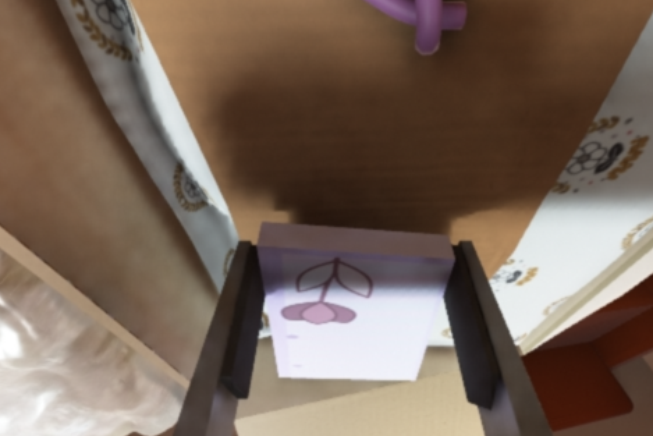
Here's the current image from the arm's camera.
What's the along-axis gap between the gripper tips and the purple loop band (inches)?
0.8 inches.
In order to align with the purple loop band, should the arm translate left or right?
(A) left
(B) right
(B)
